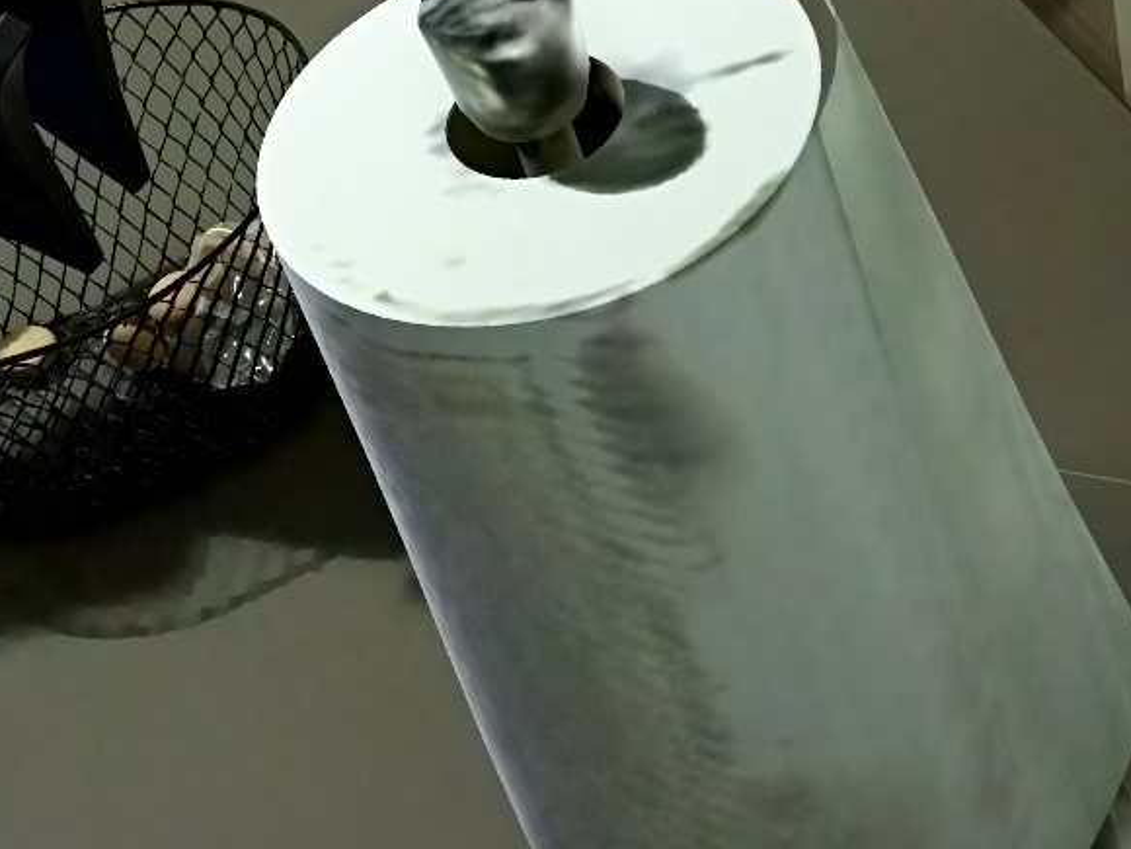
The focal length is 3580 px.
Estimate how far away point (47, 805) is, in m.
1.14
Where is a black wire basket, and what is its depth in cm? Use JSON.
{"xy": [217, 445], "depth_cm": 124.6}
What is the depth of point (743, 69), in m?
0.82
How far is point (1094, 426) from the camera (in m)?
1.13
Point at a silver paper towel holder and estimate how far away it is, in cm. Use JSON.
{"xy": [492, 2], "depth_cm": 80.3}
